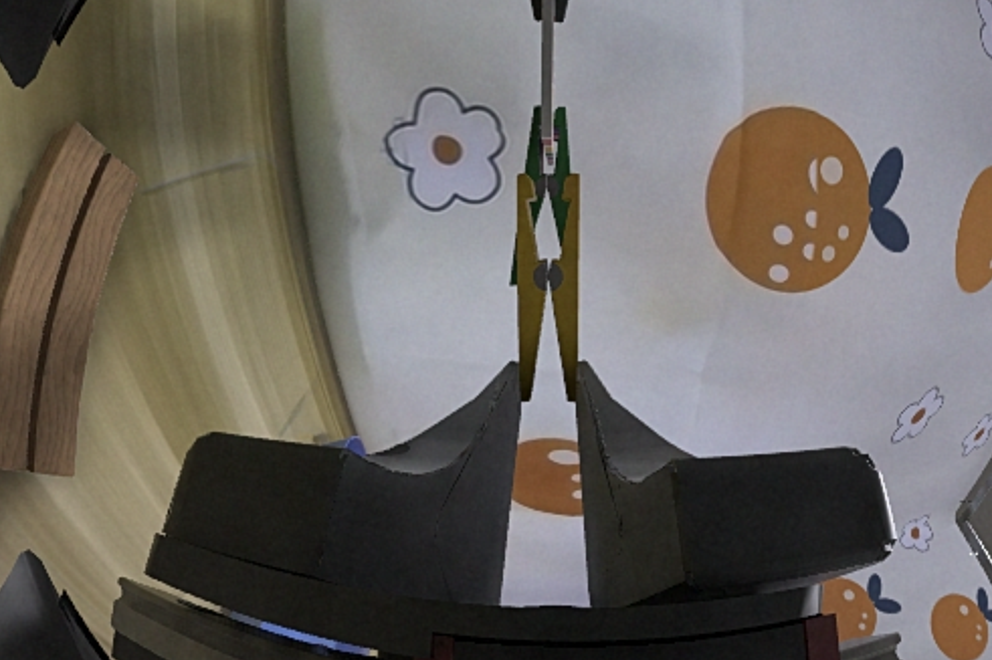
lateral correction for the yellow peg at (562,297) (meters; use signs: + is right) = 0.005
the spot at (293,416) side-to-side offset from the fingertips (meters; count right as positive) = -0.221
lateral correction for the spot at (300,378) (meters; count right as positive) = -0.221
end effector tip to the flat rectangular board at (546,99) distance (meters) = 0.076
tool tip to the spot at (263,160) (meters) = 0.294
